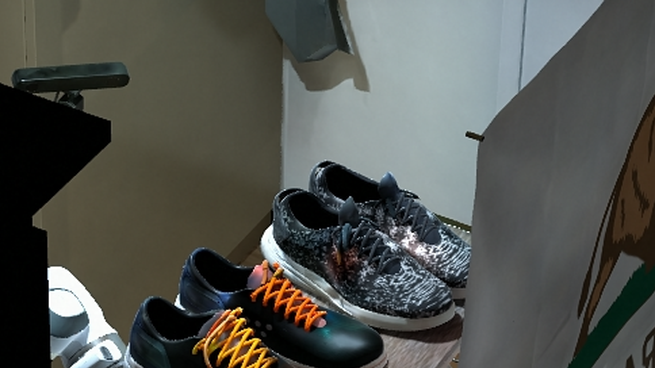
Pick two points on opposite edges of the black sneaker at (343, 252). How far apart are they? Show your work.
Physical size ≈ 28.6 cm
Opposite edges: (273, 210), (450, 318)
Size in the image = √((450 - 273)² + (318 - 210)²) = 207 px
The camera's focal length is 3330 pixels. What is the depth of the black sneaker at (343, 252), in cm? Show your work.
Distance = focal length · physical size / size in the image = 3330 · 28.6 / 207 = 460.1 cm
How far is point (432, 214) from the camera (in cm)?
453.2
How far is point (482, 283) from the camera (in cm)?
335.0
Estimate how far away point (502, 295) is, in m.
3.425
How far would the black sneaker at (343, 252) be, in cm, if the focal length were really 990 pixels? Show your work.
Distance = focal length · physical size / size in the image = 990 · 28.6 / 207 = 136.8 cm
